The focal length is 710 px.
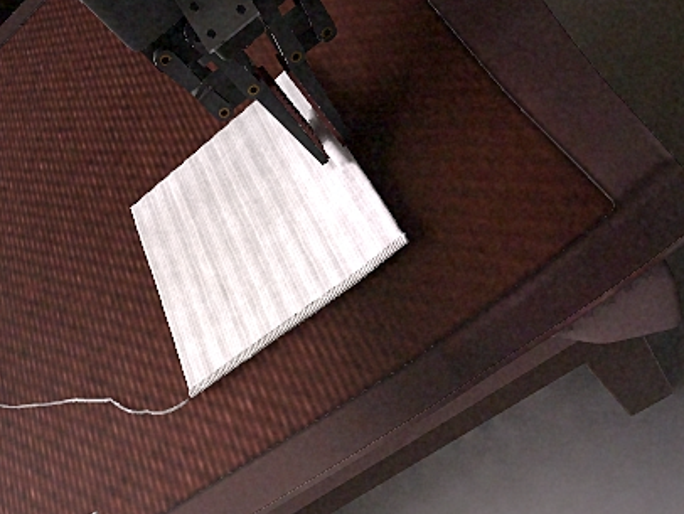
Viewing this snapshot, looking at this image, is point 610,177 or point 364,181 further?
point 364,181

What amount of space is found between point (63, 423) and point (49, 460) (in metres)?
0.027

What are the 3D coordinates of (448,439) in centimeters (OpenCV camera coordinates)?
(7.5, 13.0, 51.7)

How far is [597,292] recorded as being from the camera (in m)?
0.349

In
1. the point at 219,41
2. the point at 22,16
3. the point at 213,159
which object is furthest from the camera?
the point at 22,16

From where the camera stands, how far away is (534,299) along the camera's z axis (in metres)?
0.362

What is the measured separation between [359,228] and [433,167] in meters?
0.054

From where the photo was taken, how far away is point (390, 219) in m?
0.406

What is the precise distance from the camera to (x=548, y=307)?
357 mm

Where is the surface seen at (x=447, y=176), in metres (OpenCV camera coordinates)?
(0.058, -0.045, 0.412)

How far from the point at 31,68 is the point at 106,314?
0.329m

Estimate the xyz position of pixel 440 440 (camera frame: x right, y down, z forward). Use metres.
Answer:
(0.069, 0.131, 0.513)

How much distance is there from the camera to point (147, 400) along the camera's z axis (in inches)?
17.98

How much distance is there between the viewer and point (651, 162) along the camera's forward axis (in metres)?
0.361

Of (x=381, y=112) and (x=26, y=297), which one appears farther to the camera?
(x=26, y=297)

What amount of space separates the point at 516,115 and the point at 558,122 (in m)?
0.024

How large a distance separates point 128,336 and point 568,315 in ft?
0.956

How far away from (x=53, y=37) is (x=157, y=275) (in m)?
0.348

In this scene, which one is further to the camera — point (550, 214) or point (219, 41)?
point (550, 214)

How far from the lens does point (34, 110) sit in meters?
0.657

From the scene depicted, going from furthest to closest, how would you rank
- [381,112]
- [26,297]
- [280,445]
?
[26,297] > [381,112] > [280,445]

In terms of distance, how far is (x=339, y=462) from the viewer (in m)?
0.377

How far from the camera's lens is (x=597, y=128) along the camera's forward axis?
380 mm
